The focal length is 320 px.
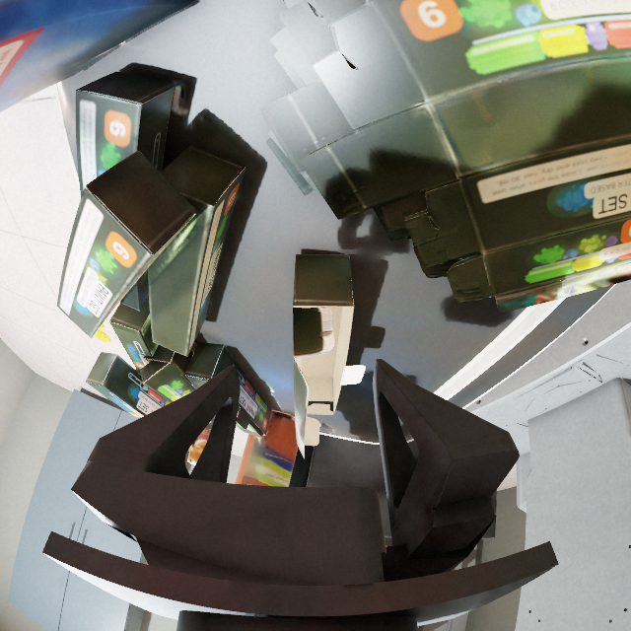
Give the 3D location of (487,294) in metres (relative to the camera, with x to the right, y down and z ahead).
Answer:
(0.092, -0.011, 0.155)

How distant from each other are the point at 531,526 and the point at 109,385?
0.556 meters

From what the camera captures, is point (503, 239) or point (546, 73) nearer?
point (546, 73)

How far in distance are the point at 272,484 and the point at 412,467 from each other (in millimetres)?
345

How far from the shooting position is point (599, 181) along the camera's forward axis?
0.288 ft

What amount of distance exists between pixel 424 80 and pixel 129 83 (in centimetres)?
13.6

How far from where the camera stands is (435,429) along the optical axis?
7.1 centimetres

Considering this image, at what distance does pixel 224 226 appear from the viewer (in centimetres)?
18.3

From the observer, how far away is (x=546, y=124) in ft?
0.264

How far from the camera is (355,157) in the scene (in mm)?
114

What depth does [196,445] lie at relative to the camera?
406 mm

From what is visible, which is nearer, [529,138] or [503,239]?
[529,138]

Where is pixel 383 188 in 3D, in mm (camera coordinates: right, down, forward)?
(27, -52, 122)

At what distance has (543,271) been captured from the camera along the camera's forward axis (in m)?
0.133

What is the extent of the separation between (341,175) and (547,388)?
1.186 feet

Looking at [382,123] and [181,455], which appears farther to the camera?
[382,123]

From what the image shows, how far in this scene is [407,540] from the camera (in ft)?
0.268
